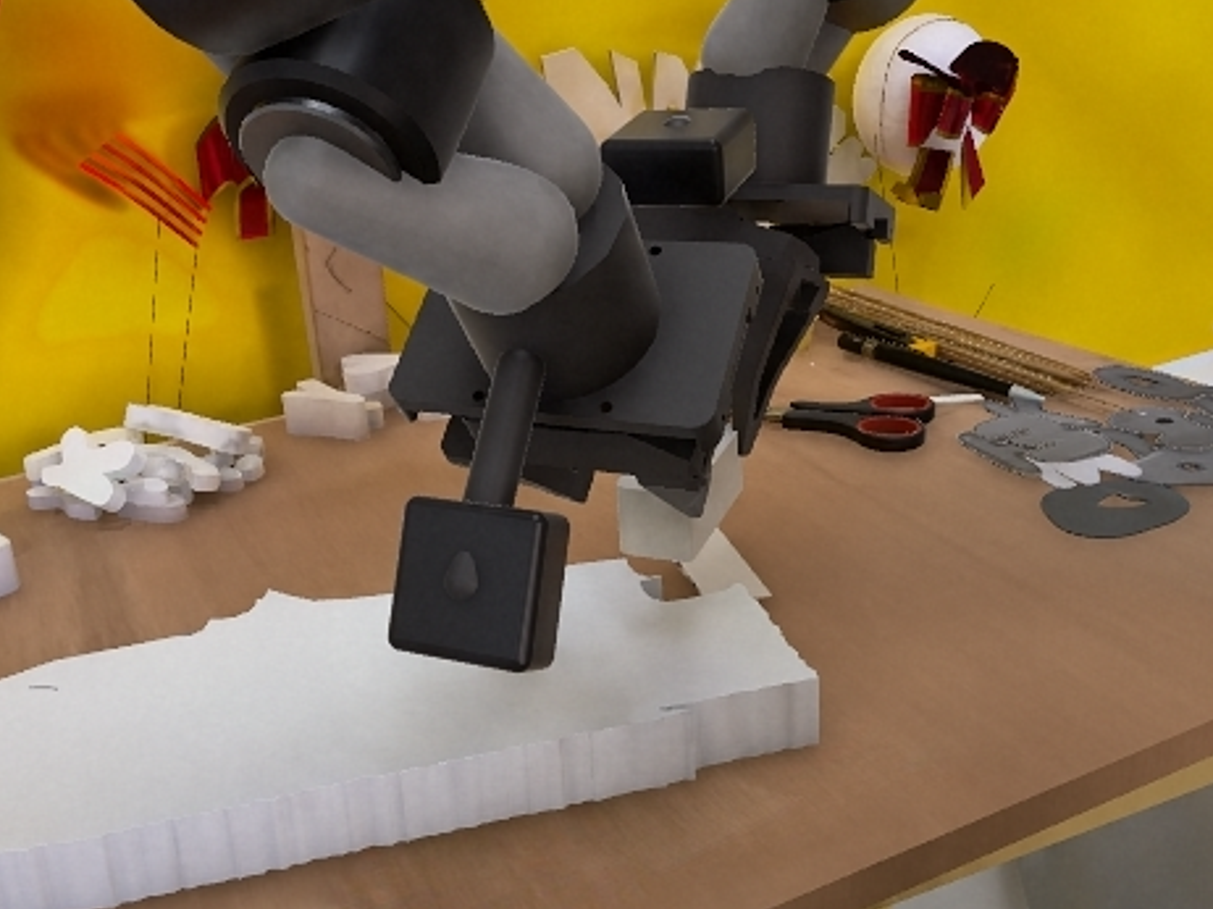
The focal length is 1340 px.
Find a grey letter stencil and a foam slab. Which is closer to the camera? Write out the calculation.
Grey letter stencil: at (1164, 382), depth ~ 74.6 cm
Foam slab: at (311, 771), depth ~ 43.3 cm
Depths: 43.3 < 74.6
Answer: foam slab
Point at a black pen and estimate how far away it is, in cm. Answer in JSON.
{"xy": [857, 342], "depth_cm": 82.9}
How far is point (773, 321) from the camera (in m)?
0.494
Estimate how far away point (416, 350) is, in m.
0.414
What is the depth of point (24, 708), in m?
0.484
